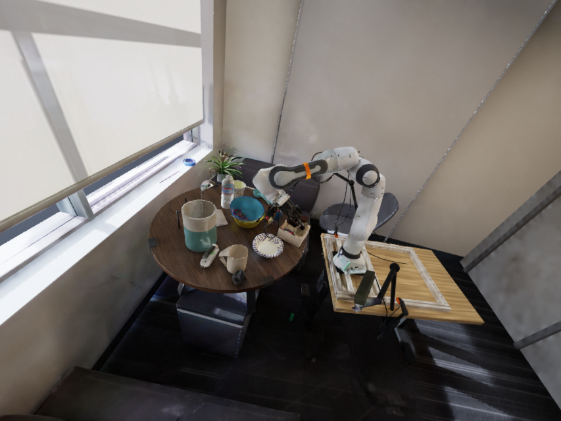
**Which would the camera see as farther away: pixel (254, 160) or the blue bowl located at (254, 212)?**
Pixel (254, 160)

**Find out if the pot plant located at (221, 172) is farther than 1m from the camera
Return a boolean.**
True

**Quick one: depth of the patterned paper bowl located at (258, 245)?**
Approximately 1.03m

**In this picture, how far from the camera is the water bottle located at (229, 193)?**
Approximately 1.15m

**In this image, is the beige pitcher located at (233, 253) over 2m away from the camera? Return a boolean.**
False

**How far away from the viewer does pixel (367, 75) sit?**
Approximately 1.79m

